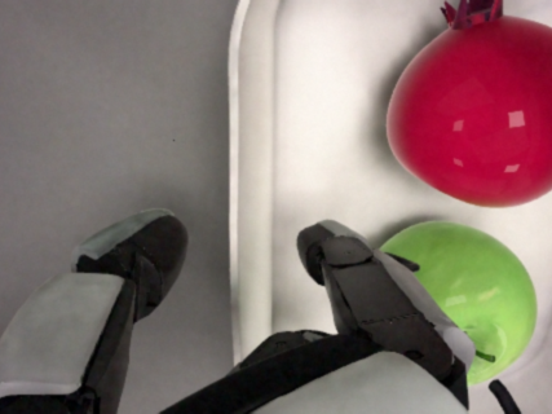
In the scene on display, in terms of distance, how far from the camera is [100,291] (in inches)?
4.82

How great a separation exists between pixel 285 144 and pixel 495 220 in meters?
0.13

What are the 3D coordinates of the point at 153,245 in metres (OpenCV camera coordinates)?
(-0.042, 0.013, 0.157)

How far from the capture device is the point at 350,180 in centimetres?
25.0

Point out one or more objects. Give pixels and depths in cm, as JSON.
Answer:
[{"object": "red pomegranate", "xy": [519, 98], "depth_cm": 15.8}]

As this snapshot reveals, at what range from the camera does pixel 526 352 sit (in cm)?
31.1

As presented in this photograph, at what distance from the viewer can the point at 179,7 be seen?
0.21 m

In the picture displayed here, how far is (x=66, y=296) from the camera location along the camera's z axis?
11.8cm

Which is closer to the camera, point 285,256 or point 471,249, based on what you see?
point 471,249

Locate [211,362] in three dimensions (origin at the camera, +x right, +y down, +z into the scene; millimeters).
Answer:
(-44, 106, 312)

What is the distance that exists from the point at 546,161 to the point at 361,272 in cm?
8.4

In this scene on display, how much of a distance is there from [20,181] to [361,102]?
186 millimetres

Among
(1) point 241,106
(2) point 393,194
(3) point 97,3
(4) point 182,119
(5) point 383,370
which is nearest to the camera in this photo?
(5) point 383,370

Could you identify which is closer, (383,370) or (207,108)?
(383,370)

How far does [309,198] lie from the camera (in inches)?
10.00

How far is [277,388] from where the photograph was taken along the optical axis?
8.4 centimetres

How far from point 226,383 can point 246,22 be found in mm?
95

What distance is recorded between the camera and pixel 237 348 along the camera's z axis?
0.595 ft
